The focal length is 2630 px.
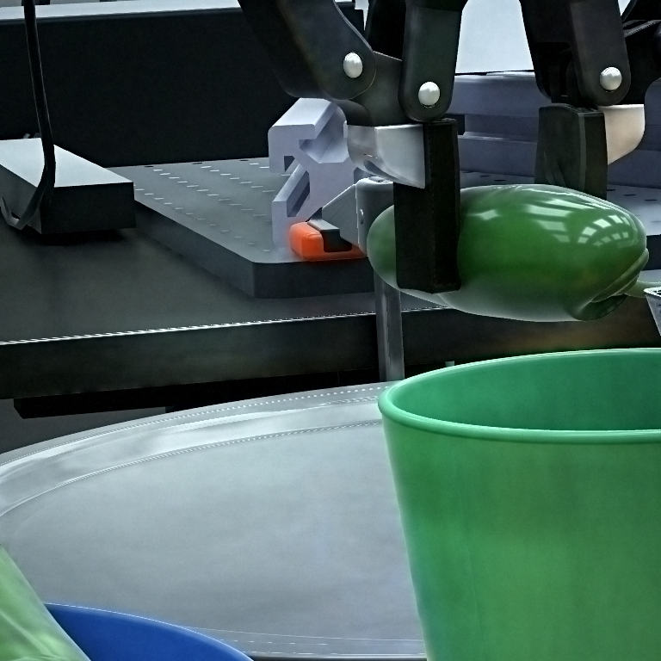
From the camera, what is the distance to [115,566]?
657 mm

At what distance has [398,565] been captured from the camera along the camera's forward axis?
0.64 m

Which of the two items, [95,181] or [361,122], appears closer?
[361,122]

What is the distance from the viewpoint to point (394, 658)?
0.53m

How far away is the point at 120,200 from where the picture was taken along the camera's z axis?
1131mm

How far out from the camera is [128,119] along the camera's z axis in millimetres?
1483

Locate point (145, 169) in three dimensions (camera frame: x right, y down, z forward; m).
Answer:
(-0.095, -0.082, 1.343)

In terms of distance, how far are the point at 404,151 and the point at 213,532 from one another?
0.508 feet

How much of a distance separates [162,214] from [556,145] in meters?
0.53

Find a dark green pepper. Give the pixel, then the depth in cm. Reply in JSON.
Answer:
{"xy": [591, 256], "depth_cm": 54.7}

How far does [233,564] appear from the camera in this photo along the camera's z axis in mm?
654

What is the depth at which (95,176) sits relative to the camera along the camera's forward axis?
117.3cm

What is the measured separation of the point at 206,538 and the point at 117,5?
3.389 ft

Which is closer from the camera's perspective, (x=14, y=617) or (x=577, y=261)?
(x=14, y=617)

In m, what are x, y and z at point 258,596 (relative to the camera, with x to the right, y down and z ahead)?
(-0.017, 0.063, 0.620)

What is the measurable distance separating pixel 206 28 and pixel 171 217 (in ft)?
1.35

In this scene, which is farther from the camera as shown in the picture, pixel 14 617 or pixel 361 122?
pixel 361 122

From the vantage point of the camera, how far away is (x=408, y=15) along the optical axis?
1.867ft
